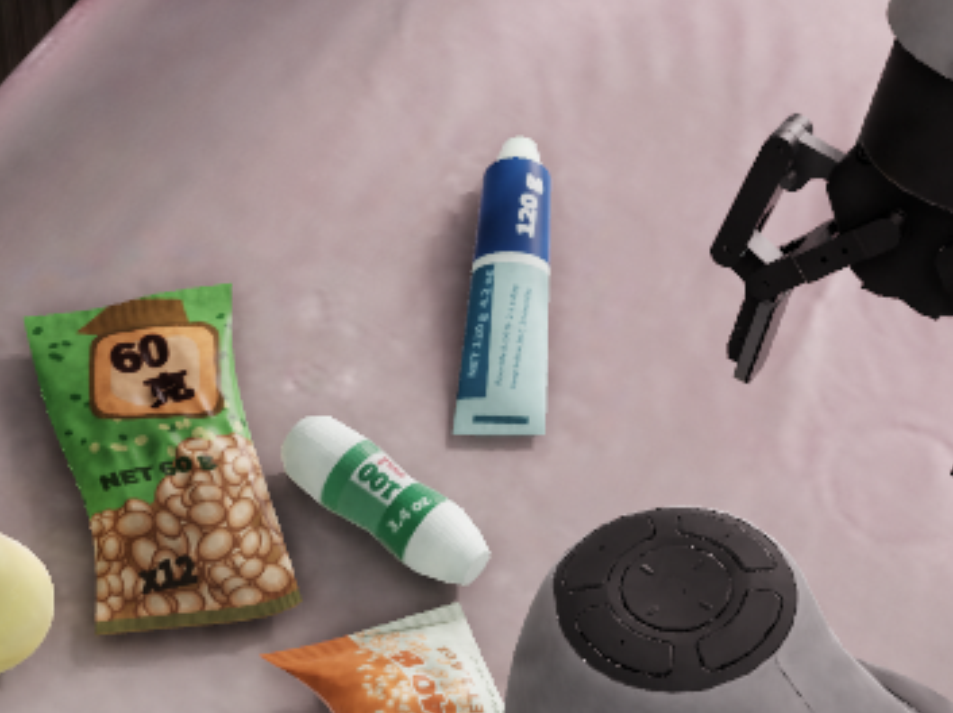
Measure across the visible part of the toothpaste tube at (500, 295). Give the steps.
Real size ≈ 4.0 cm
Edge pixels: (470, 294), (547, 298)
Size in pixels = sqrt((547 - 470)^2 + (298 - 294)^2) = 77 px
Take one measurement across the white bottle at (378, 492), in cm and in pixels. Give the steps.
Real size ≈ 3.4 cm
Edge pixels: (356, 523), (396, 467)
Size in pixels = sqrt((396 - 356)^2 + (523 - 467)^2) = 69 px
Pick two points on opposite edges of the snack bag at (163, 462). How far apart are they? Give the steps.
Real size ≈ 9.0 cm
Edge pixels: (76, 482), (252, 442)
Size in pixels = sqrt((252 - 76)^2 + (482 - 442)^2) = 180 px
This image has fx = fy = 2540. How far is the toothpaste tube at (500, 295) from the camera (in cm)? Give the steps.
Depth = focal length * real size / size in pixels = 2540 * 4.0 / 77 = 131.9 cm
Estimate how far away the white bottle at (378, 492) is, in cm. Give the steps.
Depth = focal length * real size / size in pixels = 2540 * 3.4 / 69 = 125.2 cm
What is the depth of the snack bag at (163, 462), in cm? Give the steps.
Depth = focal length * real size / size in pixels = 2540 * 9.0 / 180 = 127.0 cm
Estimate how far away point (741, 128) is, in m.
1.401
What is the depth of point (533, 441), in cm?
129.1
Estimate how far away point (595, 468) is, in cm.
128.2
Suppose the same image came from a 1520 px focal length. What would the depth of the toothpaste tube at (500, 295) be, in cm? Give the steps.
Depth = focal length * real size / size in pixels = 1520 * 4.0 / 77 = 79.0 cm
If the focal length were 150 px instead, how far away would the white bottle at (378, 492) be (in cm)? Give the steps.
Depth = focal length * real size / size in pixels = 150 * 3.4 / 69 = 7.4 cm
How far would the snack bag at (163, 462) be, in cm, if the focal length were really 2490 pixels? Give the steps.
Depth = focal length * real size / size in pixels = 2490 * 9.0 / 180 = 124.5 cm
